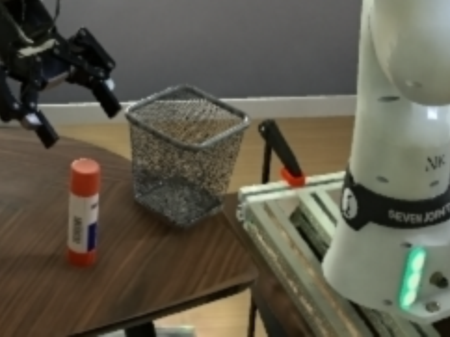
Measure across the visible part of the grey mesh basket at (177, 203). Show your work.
True size ≈ 13.8 cm
Edges: (154, 217), (197, 89)
Size in the image = √((197 - 154)² + (217 - 89)²) = 135 px
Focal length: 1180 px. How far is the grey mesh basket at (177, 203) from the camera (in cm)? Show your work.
Depth = focal length · true size / size in the image = 1180 · 13.8 / 135 = 120.6 cm
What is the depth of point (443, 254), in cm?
131.7
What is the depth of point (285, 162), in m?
1.633
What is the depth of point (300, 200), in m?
1.592
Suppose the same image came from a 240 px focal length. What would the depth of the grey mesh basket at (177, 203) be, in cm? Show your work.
Depth = focal length · true size / size in the image = 240 · 13.8 / 135 = 24.5 cm
